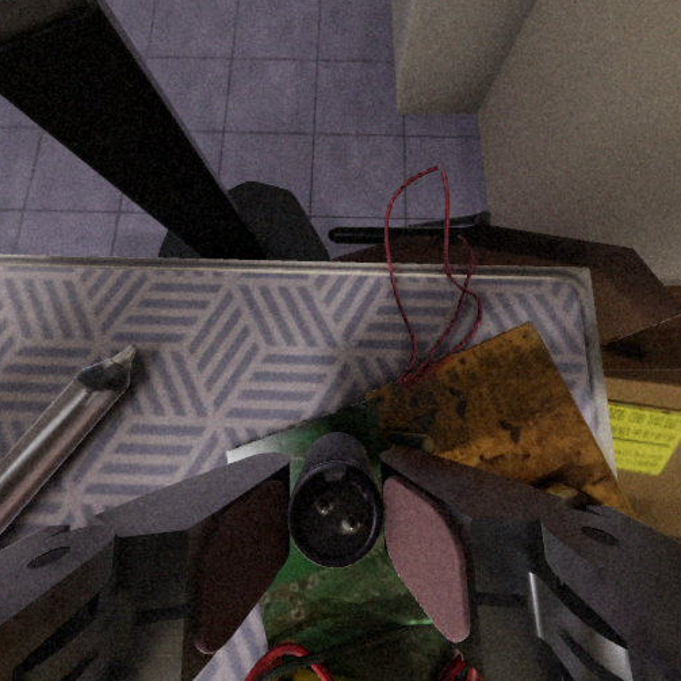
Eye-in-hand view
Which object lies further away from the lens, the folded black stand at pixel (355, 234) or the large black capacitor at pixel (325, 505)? the folded black stand
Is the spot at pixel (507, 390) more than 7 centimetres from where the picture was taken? yes
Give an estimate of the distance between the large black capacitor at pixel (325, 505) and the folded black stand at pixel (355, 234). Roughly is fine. 43 centimetres
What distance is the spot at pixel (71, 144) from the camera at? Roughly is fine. 28 centimetres
